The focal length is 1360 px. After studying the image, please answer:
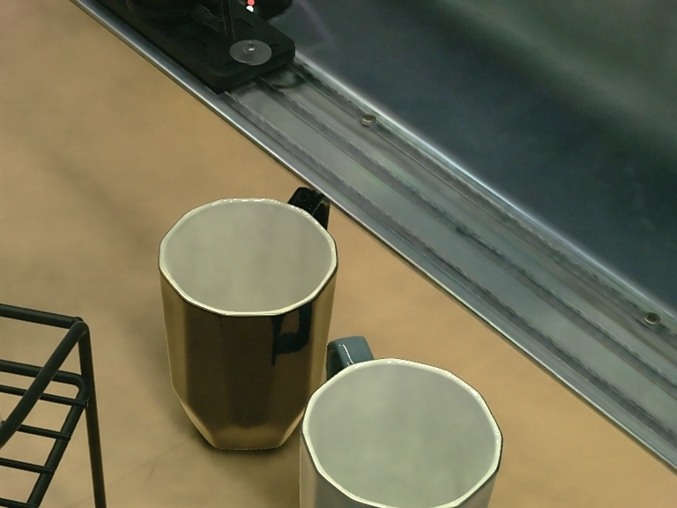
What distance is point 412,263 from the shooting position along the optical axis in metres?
0.82

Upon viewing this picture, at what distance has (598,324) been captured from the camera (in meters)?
0.79

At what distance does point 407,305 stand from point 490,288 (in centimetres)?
5.3

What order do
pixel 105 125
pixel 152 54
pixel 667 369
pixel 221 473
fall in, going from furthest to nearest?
pixel 152 54, pixel 105 125, pixel 667 369, pixel 221 473

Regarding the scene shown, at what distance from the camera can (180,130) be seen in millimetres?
897

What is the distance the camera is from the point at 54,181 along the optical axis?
33.50 inches

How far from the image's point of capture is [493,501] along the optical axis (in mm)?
683

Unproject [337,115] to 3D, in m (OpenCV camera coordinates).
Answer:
(-0.001, -0.094, 0.924)

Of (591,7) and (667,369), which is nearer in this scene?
(667,369)

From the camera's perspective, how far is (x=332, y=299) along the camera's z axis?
25.52 inches

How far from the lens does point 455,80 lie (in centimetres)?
95.9

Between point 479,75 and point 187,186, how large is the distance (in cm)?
24.0

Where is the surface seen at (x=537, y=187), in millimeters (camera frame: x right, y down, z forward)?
(127, -43, 874)

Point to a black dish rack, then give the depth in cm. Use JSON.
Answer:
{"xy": [87, 402], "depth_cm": 52.7}

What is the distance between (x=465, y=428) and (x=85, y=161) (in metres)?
0.37

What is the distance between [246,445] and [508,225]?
25.8cm

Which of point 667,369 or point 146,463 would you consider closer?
point 146,463

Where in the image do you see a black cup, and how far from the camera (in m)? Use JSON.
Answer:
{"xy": [234, 272], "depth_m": 0.697}

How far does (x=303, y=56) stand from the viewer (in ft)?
3.18
